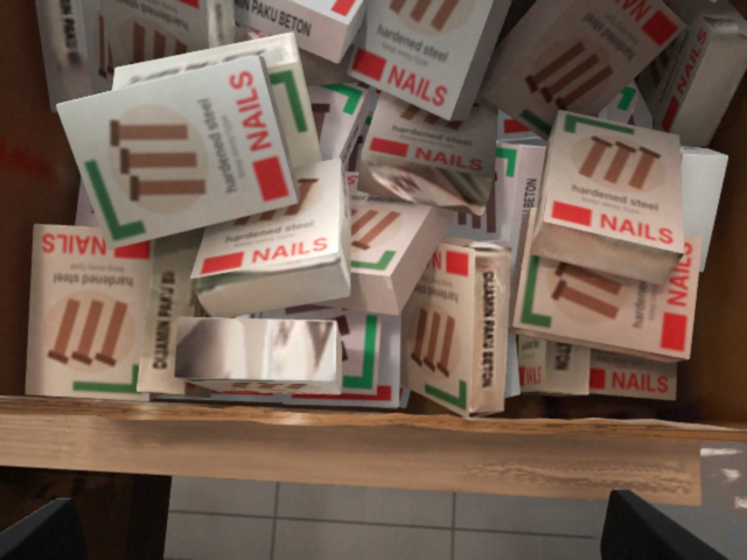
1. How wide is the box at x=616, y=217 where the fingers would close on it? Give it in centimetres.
7.0 centimeters.
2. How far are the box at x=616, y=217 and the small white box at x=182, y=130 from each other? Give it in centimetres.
20.7 centimeters.
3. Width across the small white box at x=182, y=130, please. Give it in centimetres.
9.3 centimeters.
